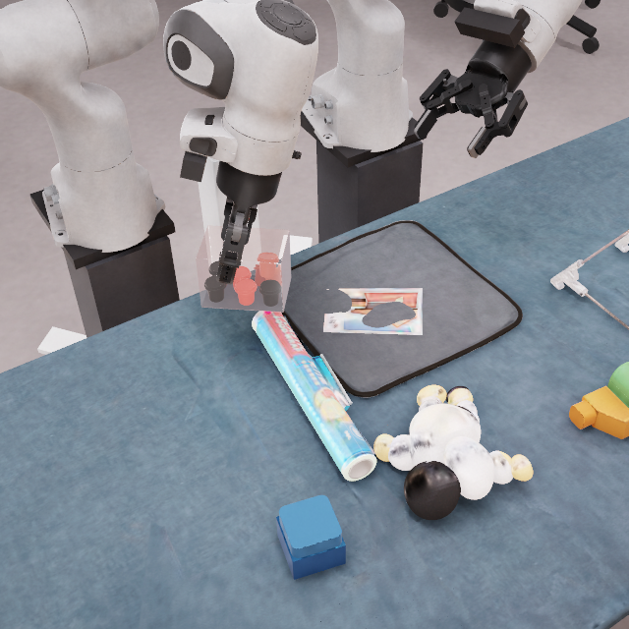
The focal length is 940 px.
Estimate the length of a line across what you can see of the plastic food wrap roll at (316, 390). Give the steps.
Real size ≈ 6.1 cm
Opposite edges: (298, 402), (337, 378)
Size in the image = sqrt((337 - 298)^2 + (402 - 378)^2) = 46 px
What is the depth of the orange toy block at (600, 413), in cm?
122.4
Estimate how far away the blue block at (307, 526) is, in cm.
105.8
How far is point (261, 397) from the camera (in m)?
1.251
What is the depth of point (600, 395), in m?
1.199
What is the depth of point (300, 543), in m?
1.021
